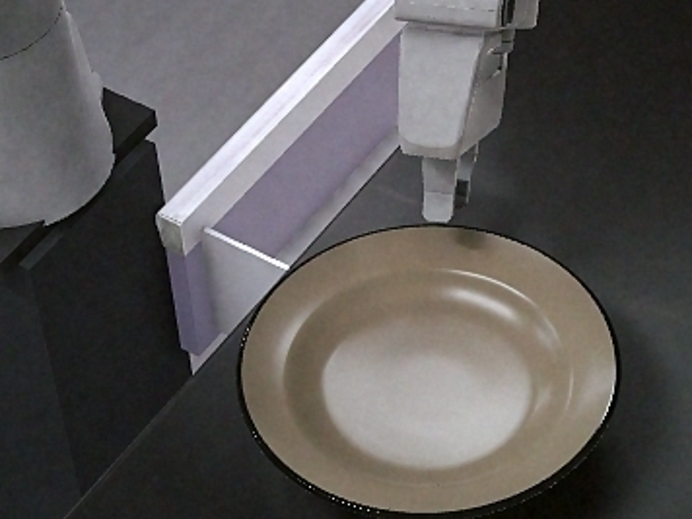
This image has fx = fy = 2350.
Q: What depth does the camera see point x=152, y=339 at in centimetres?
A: 175
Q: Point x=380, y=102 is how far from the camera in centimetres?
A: 187
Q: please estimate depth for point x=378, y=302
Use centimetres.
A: 146
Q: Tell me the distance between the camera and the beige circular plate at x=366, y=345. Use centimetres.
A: 145
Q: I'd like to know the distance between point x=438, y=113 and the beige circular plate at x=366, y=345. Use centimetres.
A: 17
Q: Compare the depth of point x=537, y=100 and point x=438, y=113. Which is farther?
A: point x=537, y=100
